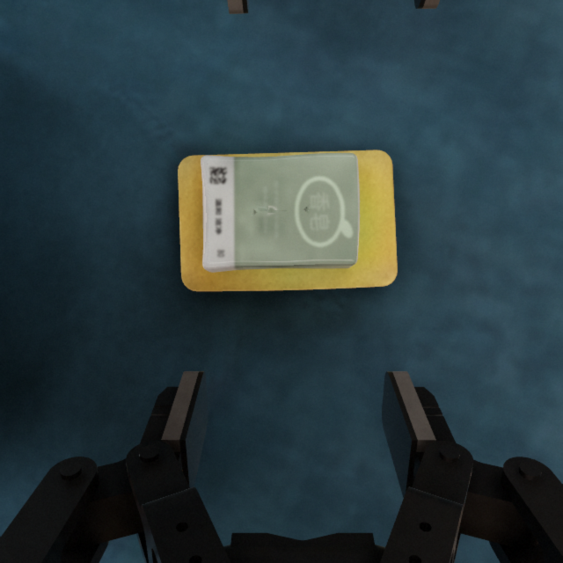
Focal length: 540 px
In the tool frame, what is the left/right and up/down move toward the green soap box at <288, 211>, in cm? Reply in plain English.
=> To aim the arm at the green soap box, jog it 0.2 cm to the left and 4.0 cm up.
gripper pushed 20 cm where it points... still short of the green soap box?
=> no
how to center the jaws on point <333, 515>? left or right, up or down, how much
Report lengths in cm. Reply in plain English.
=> In the wrist camera view, aligning the jaws with point <333, 515> takes a move of 2.4 cm to the right and 12.3 cm down.
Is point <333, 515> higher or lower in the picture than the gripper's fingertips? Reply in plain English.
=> Point <333, 515> is lower in the picture.
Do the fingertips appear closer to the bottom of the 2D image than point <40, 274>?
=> Yes.
